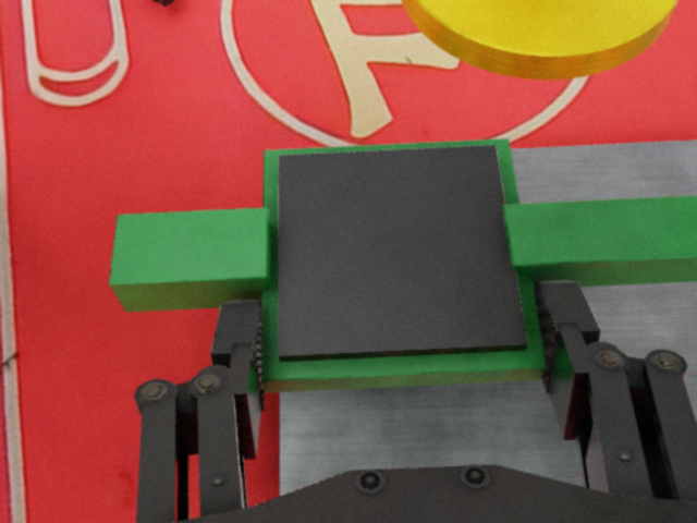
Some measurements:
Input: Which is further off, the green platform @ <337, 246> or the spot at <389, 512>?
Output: green platform @ <337, 246>
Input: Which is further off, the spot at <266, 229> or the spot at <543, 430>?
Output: spot at <543, 430>
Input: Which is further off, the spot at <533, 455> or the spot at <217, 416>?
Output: spot at <533, 455>
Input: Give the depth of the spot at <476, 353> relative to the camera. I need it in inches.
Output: 6.7
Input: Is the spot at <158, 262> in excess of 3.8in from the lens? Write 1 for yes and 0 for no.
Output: 1
